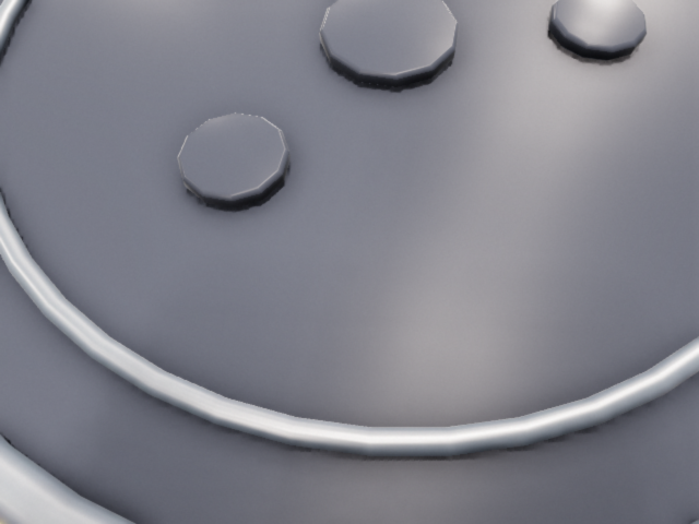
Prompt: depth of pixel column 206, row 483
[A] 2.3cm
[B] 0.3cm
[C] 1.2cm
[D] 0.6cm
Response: A

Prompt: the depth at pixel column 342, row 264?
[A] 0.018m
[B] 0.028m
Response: B

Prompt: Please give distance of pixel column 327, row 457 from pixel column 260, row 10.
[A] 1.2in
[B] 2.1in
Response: A

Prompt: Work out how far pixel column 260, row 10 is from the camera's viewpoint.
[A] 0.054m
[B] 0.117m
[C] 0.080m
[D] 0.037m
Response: D

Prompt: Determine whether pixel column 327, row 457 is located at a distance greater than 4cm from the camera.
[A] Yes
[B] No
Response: B

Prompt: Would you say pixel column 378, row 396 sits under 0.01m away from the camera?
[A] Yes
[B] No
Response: B

